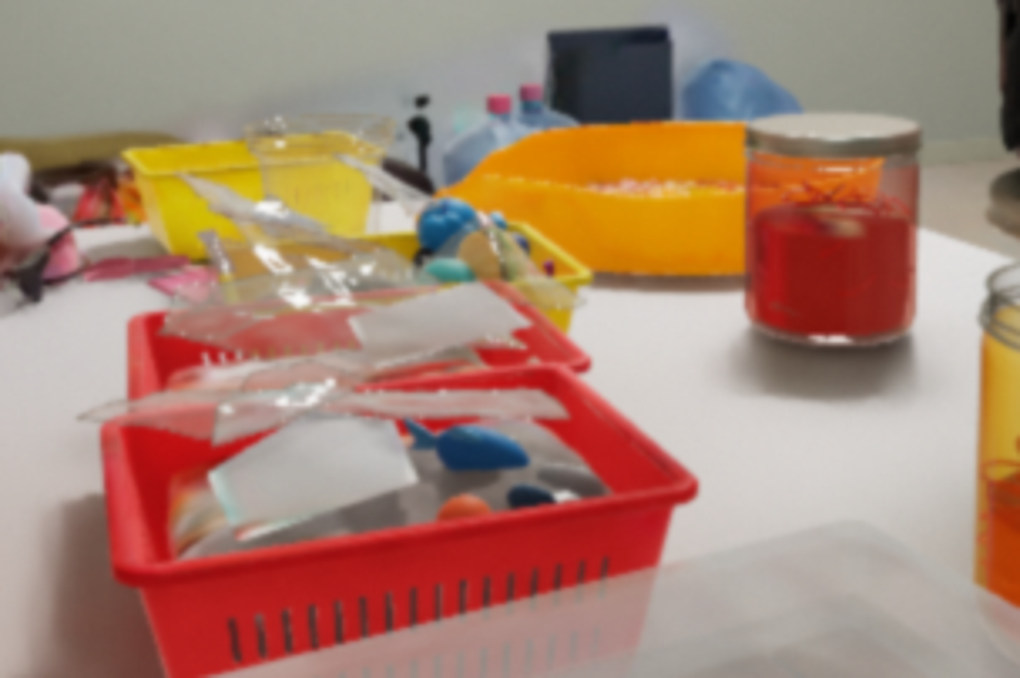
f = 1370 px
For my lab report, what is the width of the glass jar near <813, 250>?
Approx. 79mm
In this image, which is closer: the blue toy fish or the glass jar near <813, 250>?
The blue toy fish
